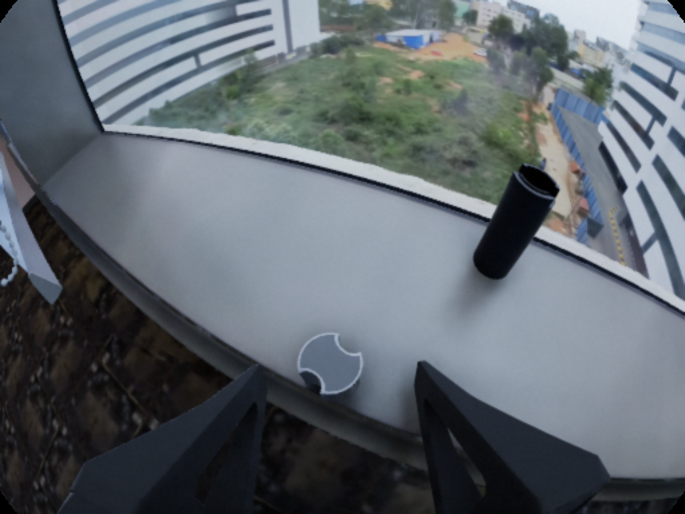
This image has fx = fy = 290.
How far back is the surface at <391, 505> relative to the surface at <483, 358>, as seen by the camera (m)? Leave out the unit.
0.656
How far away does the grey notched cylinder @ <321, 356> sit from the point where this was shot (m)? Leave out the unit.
0.098
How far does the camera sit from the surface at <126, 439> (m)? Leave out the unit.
0.862
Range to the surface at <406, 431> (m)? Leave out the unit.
0.100
